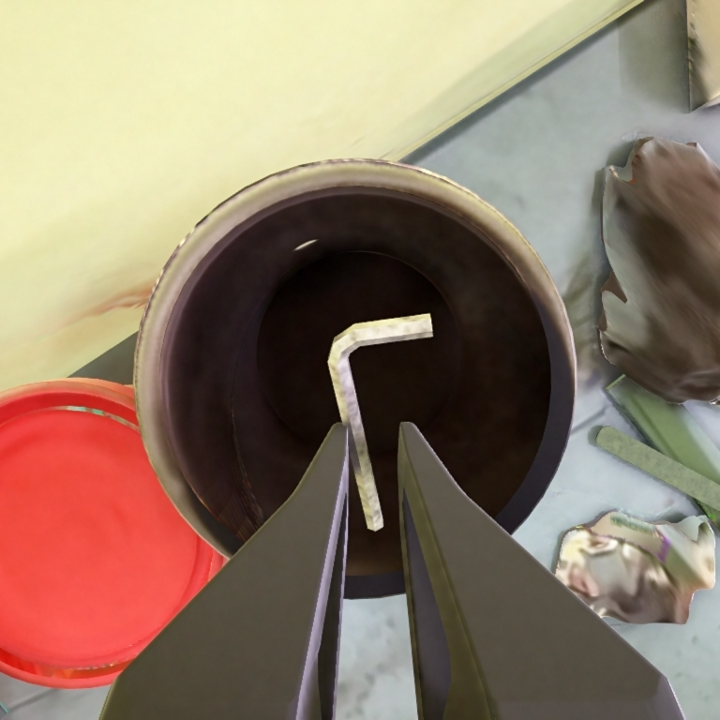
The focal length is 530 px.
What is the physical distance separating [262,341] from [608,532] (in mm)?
213

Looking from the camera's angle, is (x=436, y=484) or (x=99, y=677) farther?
(x=99, y=677)

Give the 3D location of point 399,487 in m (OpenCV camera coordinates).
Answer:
(0.009, 0.029, 0.123)

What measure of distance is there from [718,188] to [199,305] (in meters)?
0.24

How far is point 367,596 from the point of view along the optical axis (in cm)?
15.0

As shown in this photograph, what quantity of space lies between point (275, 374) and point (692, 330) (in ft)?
0.65

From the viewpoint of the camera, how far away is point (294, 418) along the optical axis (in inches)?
11.07

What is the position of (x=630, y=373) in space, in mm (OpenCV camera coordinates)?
(138, 7, 273)

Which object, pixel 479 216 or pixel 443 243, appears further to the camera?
pixel 443 243

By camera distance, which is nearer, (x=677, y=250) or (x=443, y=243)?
(x=443, y=243)

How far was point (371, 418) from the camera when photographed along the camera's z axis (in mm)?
281

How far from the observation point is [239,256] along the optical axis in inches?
6.74

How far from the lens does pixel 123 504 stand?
200 mm

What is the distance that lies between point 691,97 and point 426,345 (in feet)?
0.61

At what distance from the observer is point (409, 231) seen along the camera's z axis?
192mm

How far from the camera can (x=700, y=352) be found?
0.23 metres

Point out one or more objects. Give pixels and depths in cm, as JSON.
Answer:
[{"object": "hex key", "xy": [346, 399], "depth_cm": 11.5}, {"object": "long green strip", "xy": [692, 487], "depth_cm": 28.5}]

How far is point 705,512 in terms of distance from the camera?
288 millimetres
